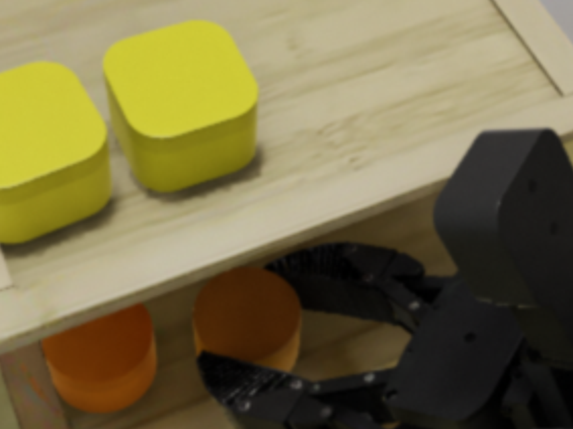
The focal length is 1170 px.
The real-world distance between the yellow square container at pixel 201,166 and the orange round container at pixel 75,397 is approximately 15 centimetres.
Comparing the orange round container at pixel 75,397 with the yellow square container at pixel 201,166, the object at greater depth is the orange round container.
The z-distance from the camera to pixel 92,355 is 56 centimetres.
Seen from the camera, pixel 424,387 lies at a depth of 47 centimetres.
In this photo, of pixel 567,225 and pixel 215,223, the one closer to the camera is pixel 567,225.
